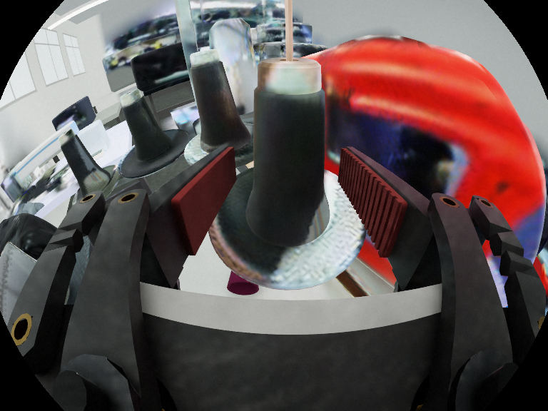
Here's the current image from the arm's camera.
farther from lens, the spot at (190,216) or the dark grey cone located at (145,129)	The dark grey cone located at (145,129)
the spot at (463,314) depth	14 mm
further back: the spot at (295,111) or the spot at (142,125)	The spot at (142,125)
